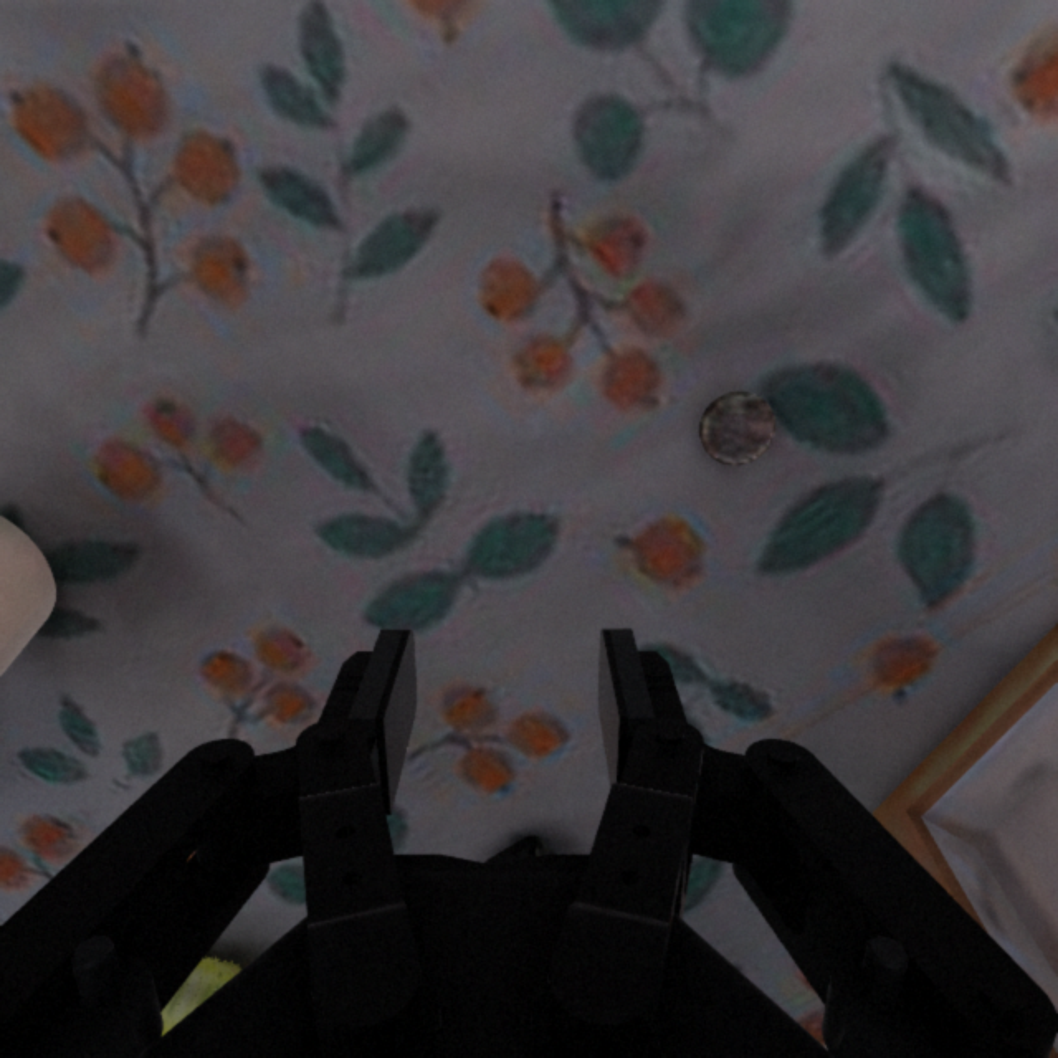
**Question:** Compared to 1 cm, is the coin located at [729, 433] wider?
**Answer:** Yep.

